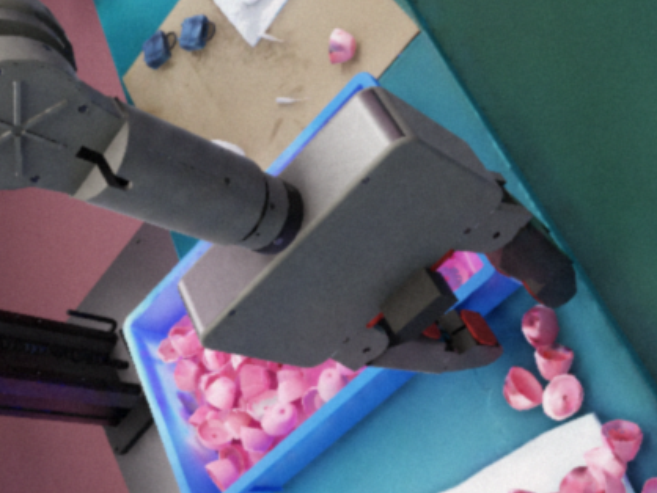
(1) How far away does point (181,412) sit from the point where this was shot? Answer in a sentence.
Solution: The distance from the camera to point (181,412) is 36.1 inches.
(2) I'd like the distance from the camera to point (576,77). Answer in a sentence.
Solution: From the viewpoint of this photo, point (576,77) is 31.6 inches away.
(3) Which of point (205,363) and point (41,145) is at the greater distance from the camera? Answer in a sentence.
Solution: Depth comparison of point (205,363) and point (41,145): the farther is point (205,363).
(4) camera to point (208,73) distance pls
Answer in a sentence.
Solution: The distance between the lens and point (208,73) is 43.3 inches.
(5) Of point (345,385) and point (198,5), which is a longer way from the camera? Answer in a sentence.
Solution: Of the pair point (345,385) and point (198,5), the one farther out is point (198,5).
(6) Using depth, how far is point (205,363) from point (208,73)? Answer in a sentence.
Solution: Measured point to point, point (205,363) and point (208,73) are 15.7 inches apart.
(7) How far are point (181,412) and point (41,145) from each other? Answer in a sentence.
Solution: The distance separating point (181,412) and point (41,145) is roughly 23.6 inches.
